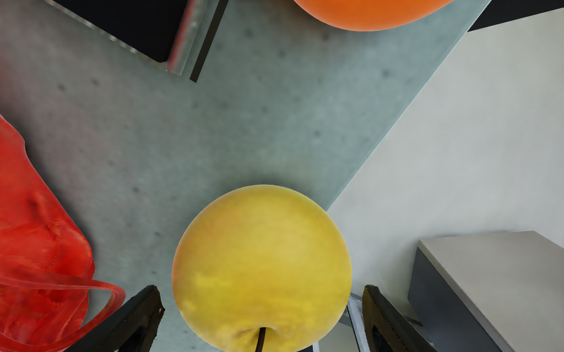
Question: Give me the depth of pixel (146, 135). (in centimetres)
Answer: 11.8 centimetres or so.

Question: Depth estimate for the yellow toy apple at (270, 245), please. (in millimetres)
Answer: It's 72 millimetres away.

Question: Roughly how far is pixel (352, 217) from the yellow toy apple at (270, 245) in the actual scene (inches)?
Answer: Roughly 42.2 inches in a straight line.

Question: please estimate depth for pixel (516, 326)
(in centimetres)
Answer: The depth is 69.5 centimetres.

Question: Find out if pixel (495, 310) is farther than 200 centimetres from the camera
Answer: No.

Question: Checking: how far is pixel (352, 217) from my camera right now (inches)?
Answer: It's roughly 42.1 inches from the lens.

